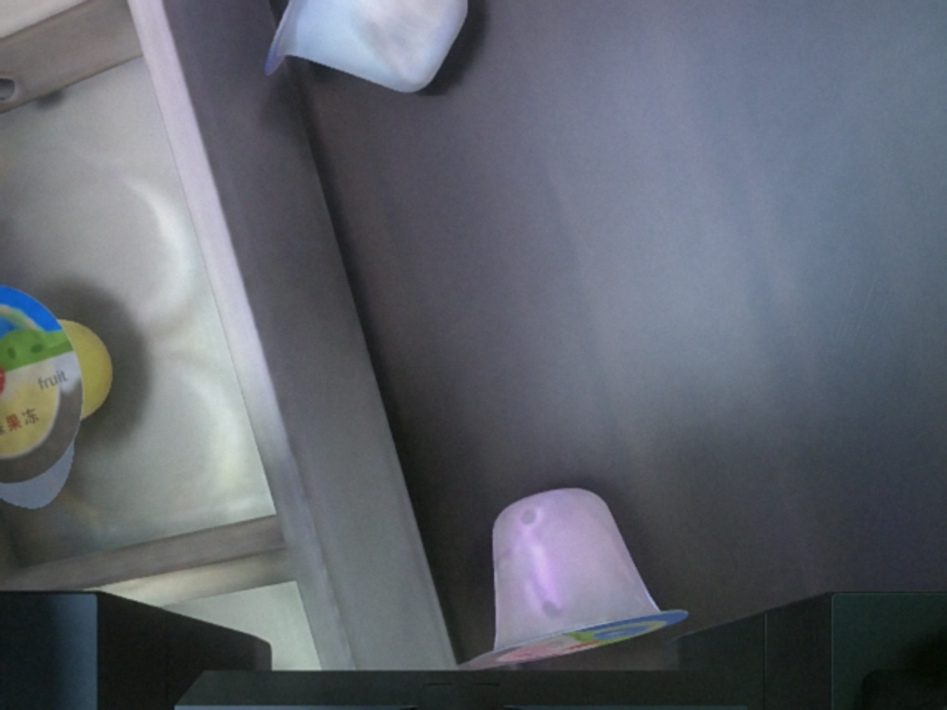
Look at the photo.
(1) Distance from the jaw tips to the point at (782, 481) along the approach axis?
[A] 46 mm [B] 97 mm
Solution: A
(2) How far should the fingers shift up or down, in the wrist frame, to be in line with the point at (853, 462)?
[A] up 33 mm [B] down 33 mm
Solution: A
(3) Which way should you move, and how far in each direction, so you point directly at the point at (88, 417)?
[A] left 105 mm, then down 38 mm [B] left 105 mm, then up 38 mm [C] right 105 mm, then down 38 mm [D] right 105 mm, then up 38 mm
Solution: B
